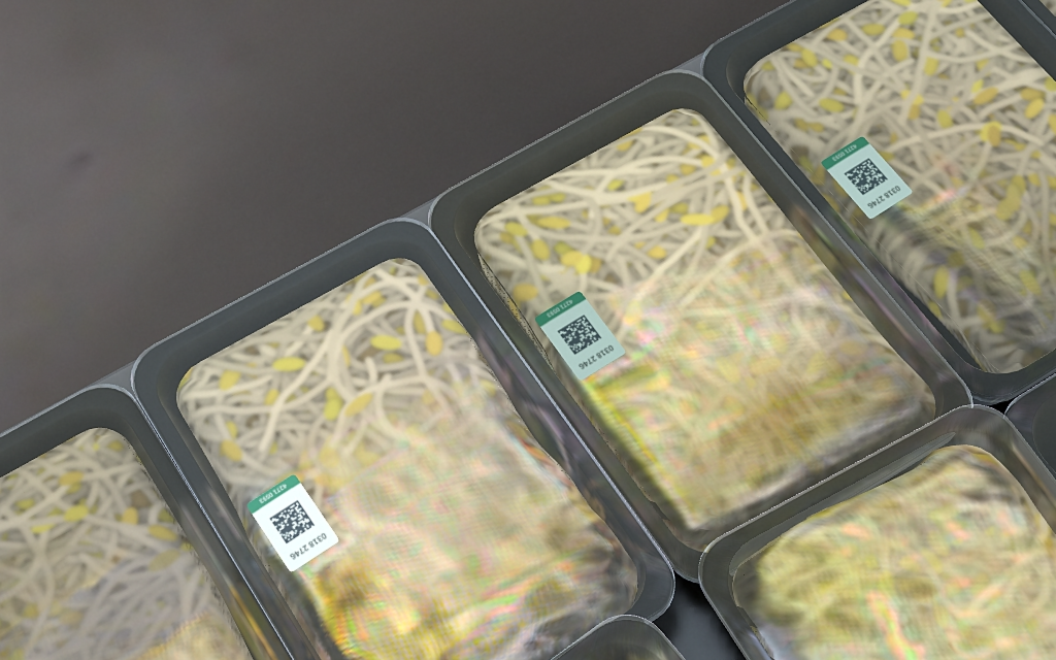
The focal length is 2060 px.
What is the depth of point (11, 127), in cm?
183.7
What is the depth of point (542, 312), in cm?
73.3
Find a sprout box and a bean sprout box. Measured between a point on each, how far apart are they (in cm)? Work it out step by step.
Sprout box: pixel (439, 446), depth: about 70.7 cm
Bean sprout box: pixel (641, 260), depth: about 74.0 cm
Gap across the image: about 9.6 cm
Depth gap = 74.0 - 70.7 = 3.3 cm
Total distance = sqrt(gap across the image^2 + depth gap^2) = sqrt(9.6^2 + 3.3^2) = 10.2 cm
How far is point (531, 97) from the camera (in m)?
1.82
